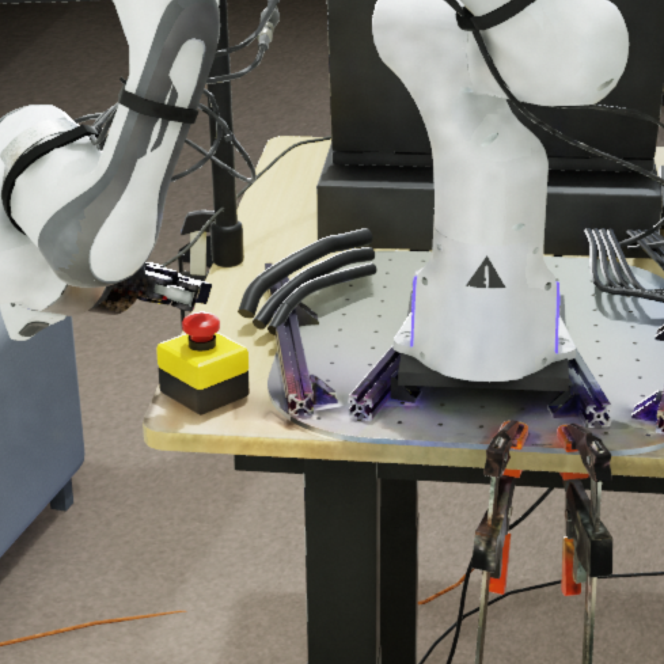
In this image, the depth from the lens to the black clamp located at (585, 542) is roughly one hundred forty-eight centimetres.
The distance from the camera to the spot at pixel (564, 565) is one hundred fifty-seven centimetres.
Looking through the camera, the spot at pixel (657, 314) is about one hundred seventy-eight centimetres away.
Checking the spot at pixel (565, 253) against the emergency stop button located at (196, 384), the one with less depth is the emergency stop button located at (196, 384).
